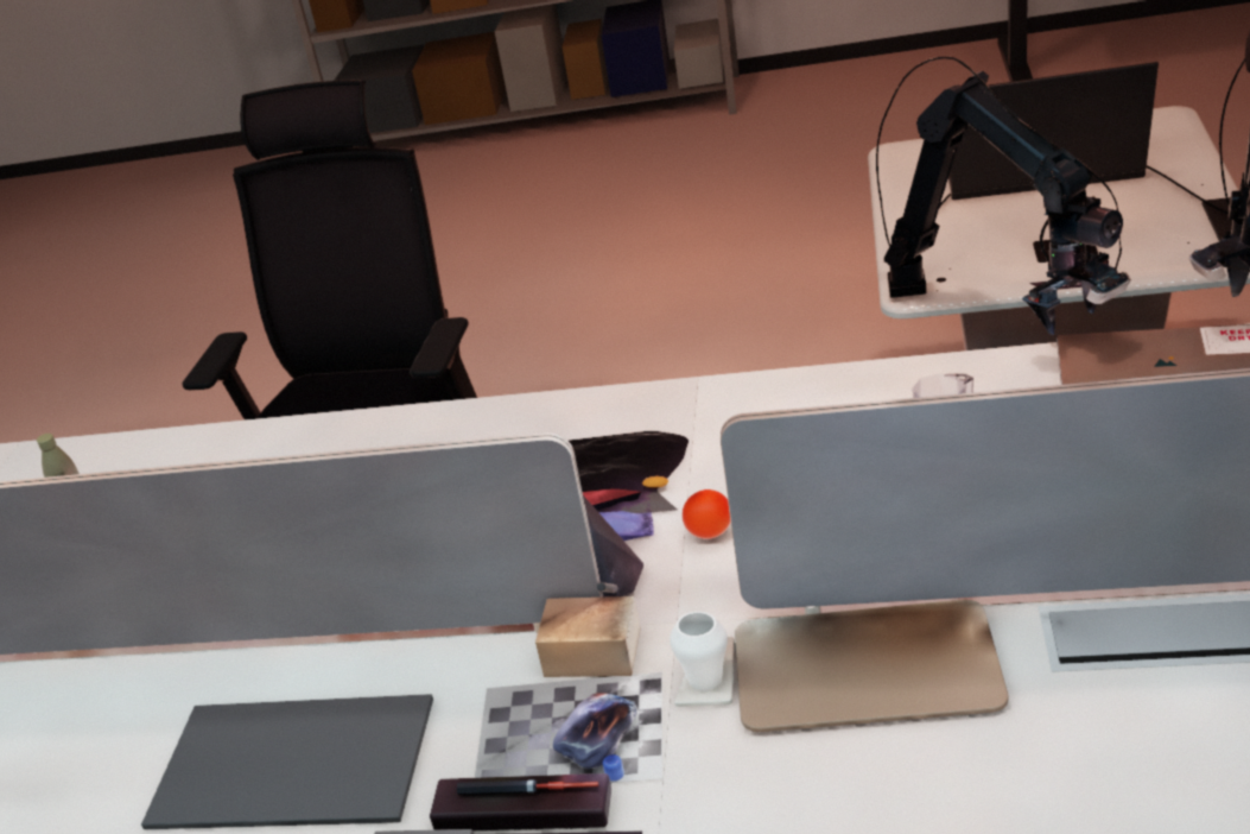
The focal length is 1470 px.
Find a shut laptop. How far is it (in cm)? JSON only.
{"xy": [843, 681], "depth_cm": 198.6}
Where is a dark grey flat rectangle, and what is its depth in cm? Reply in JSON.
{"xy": [279, 741], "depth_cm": 211.5}
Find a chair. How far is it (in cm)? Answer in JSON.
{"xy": [356, 317], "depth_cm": 358.0}
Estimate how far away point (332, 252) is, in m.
3.51
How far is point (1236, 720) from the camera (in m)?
1.82
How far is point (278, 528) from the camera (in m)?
2.16
